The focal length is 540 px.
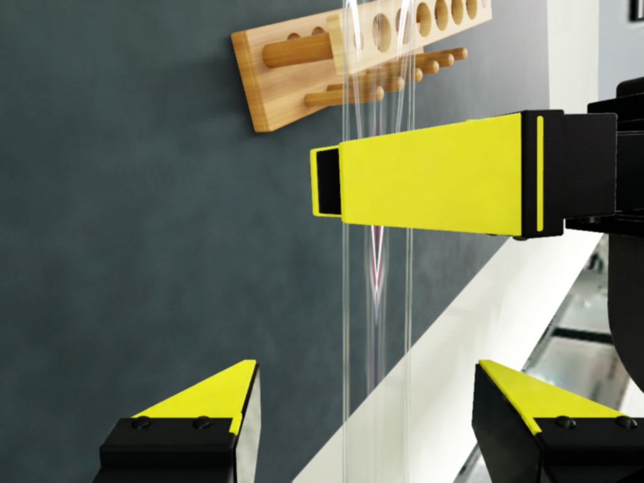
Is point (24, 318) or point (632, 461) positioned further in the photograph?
point (24, 318)

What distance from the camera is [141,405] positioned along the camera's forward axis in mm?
319

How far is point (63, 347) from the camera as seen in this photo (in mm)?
278

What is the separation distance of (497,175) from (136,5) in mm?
255

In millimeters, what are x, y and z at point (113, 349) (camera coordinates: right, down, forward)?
(-116, 60, 301)

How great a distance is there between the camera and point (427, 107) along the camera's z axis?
580mm

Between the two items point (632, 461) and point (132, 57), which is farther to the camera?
point (132, 57)

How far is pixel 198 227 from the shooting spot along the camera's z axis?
0.343 metres

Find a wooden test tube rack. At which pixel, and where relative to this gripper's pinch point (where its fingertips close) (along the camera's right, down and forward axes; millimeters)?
[268,63], offset (-46, -158, 220)

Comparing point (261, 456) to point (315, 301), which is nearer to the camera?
point (261, 456)

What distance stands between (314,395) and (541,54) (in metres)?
0.717

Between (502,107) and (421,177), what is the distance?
70.7 centimetres

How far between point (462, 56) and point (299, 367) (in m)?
0.295

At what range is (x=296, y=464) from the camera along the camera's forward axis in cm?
44.3

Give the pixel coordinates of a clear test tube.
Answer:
[385,335]

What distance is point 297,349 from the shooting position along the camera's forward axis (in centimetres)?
43.3

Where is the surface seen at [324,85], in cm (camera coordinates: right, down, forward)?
(0.2, -11.8, 41.1)

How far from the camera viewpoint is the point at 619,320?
19.7cm

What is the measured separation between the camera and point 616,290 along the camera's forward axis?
0.197 m
